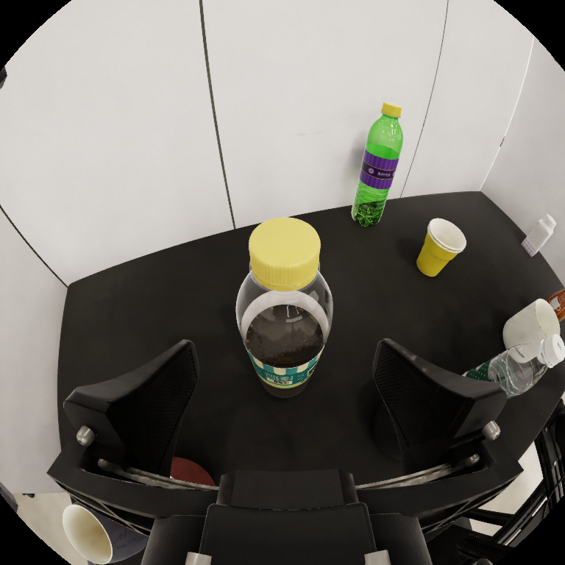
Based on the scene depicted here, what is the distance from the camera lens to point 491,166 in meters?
0.514

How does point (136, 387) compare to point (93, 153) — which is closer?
point (136, 387)

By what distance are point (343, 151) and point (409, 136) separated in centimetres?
16.0

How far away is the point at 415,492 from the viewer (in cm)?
3.1

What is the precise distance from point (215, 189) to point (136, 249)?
0.631ft

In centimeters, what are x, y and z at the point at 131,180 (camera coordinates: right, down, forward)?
(-23.2, -15.6, 30.0)

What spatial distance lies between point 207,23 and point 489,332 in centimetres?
63.0

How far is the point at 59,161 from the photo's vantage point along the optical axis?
215 millimetres

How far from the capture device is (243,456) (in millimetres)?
237

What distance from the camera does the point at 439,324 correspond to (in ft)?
1.092

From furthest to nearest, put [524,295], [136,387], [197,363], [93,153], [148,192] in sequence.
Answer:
[524,295] → [148,192] → [93,153] → [197,363] → [136,387]

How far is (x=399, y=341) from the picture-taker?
320mm

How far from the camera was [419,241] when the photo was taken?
17.26 inches

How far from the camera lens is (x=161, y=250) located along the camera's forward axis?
0.428 m

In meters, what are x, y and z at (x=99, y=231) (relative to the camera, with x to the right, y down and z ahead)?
(-0.324, -0.091, 0.339)

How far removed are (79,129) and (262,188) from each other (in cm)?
31.9

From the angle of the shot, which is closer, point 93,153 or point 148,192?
point 93,153
